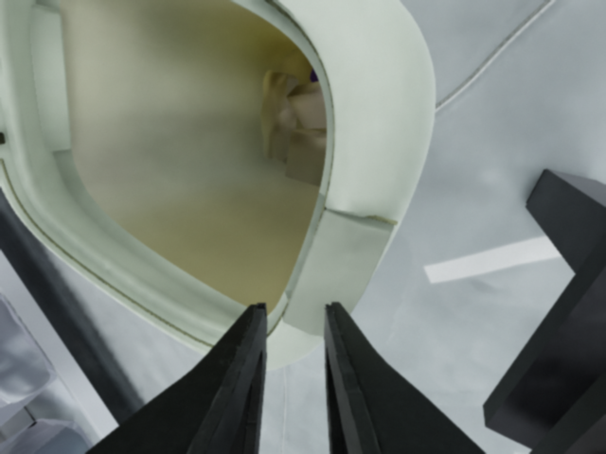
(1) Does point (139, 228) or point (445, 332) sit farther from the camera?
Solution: point (445, 332)
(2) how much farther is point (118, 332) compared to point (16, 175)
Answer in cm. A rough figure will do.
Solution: 86
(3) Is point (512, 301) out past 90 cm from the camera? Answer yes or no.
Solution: No
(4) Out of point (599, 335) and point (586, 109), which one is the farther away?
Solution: point (586, 109)
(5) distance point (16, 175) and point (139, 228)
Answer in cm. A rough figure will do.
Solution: 9
